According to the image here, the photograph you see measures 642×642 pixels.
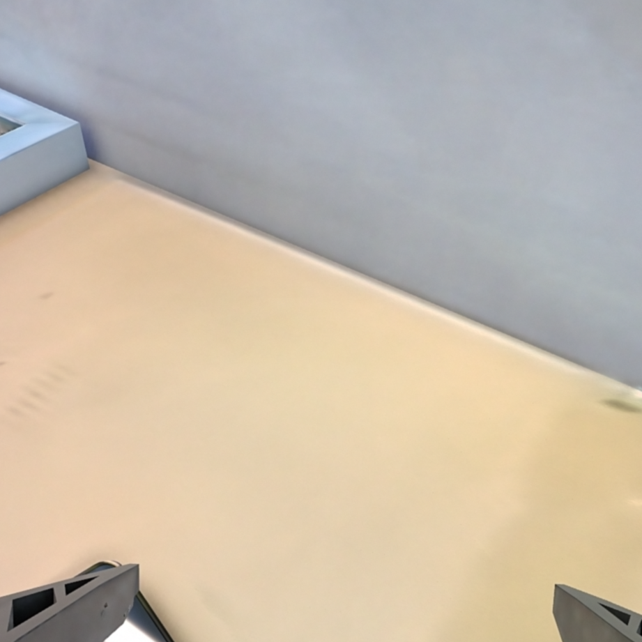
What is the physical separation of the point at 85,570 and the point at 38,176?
0.957 feet

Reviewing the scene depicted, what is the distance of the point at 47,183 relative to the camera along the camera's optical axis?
48.9 centimetres

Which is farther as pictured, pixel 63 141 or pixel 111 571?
pixel 63 141

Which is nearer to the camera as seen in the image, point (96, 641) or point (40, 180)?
point (96, 641)

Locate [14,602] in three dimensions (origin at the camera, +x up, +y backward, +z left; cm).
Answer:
(-3.5, -9.3, 3.8)

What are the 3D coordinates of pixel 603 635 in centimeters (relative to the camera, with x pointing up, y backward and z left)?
(-4.0, -9.3, -3.6)

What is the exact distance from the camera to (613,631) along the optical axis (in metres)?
0.090

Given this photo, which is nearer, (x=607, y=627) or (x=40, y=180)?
(x=607, y=627)

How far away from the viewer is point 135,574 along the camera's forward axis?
11.3cm

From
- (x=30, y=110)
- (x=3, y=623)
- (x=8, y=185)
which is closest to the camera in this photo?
(x=3, y=623)

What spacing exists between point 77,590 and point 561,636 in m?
0.069

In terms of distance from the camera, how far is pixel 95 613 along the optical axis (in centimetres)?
9.8

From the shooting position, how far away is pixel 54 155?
48.4cm

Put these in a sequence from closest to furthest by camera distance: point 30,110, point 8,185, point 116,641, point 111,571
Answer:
point 111,571 < point 116,641 < point 8,185 < point 30,110

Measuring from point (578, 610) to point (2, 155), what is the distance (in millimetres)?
445

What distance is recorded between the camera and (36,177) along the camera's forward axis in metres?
0.480

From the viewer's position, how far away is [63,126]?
1.590ft

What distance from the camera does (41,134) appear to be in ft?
1.564

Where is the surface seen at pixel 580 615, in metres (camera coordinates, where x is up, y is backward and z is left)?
(-0.040, -0.102, -0.036)

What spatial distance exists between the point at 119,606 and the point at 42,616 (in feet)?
0.073

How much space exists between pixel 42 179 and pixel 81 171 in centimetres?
3.1

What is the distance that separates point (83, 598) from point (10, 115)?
471 millimetres

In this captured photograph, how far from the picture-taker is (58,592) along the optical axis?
96mm
